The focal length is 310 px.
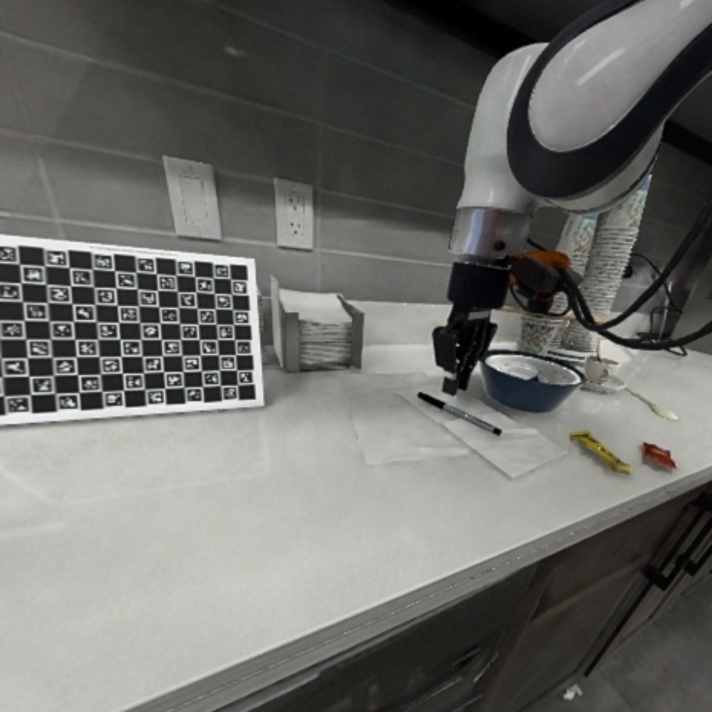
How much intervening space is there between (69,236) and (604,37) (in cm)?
71.7

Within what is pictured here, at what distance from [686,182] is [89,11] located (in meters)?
1.561

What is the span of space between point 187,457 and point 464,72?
86.8 centimetres

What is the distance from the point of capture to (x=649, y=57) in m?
0.183

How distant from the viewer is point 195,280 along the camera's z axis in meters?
0.450

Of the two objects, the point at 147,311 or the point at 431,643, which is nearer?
the point at 431,643

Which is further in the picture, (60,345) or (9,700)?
(60,345)

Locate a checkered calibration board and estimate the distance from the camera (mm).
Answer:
[89, 319], 416 mm

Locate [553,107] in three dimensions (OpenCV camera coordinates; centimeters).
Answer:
(13.6, -15.8, 21.3)

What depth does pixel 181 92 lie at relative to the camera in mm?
590

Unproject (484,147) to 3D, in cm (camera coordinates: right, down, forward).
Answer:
(13.8, -20.0, 32.8)

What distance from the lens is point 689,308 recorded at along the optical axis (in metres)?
1.062

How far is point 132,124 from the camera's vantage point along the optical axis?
1.916ft

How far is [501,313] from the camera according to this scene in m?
0.888

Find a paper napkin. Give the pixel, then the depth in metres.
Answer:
(522, 443), 0.366 metres

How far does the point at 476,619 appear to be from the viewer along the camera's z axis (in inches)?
9.67

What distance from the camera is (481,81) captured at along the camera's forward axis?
0.711 meters

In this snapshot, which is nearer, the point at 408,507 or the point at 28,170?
the point at 408,507

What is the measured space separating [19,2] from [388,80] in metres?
0.510
